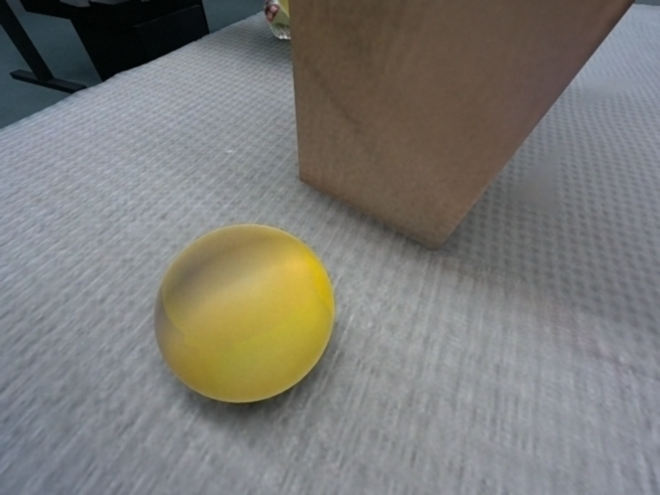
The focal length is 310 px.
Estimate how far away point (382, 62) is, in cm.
13.6
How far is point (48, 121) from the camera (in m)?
0.26
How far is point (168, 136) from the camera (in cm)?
24.6
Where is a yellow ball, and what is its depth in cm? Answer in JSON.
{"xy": [253, 314], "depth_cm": 8.6}
